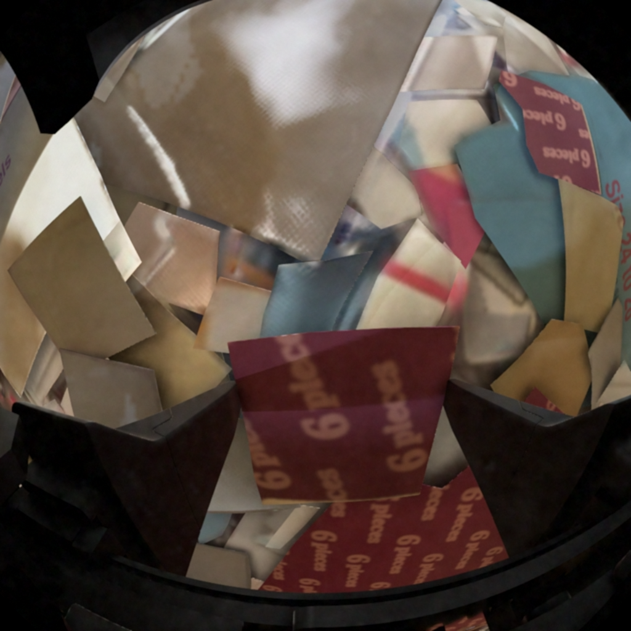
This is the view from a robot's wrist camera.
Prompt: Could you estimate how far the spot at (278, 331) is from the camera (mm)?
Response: 148 mm

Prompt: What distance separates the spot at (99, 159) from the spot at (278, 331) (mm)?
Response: 159 mm

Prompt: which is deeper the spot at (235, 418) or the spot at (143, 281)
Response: the spot at (143, 281)

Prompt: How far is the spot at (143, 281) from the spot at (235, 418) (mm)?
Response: 96 mm

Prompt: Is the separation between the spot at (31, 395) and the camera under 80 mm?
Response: no

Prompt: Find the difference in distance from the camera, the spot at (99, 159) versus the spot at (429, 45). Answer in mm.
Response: 25 mm

